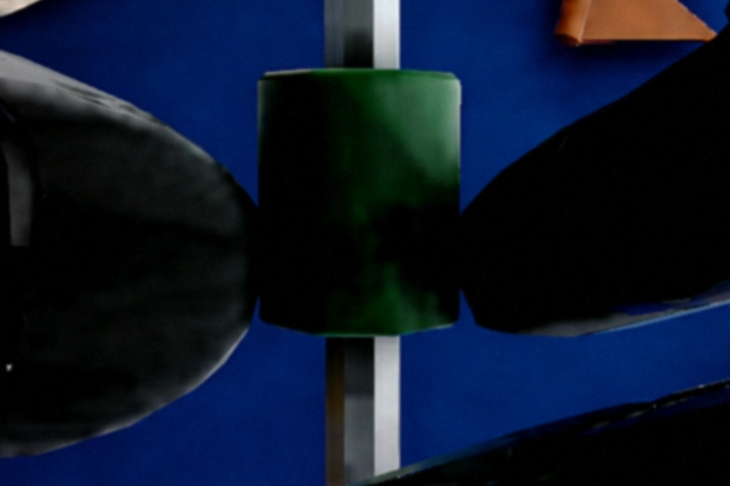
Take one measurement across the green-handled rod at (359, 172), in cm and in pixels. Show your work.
True size ≈ 1.9 cm
Opposite edges: (257, 172), (459, 172)
Size in the image = 459 - 257 = 202 px
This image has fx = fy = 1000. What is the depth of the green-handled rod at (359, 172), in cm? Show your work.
Distance = focal length · true size / size in the image = 1000 · 1.9 / 202 = 9.4 cm
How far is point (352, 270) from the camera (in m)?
0.088
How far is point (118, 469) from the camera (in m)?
0.169
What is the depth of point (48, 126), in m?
0.072
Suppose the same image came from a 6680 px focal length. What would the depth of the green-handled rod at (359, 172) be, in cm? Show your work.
Distance = focal length · true size / size in the image = 6680 · 1.9 / 202 = 62.8 cm
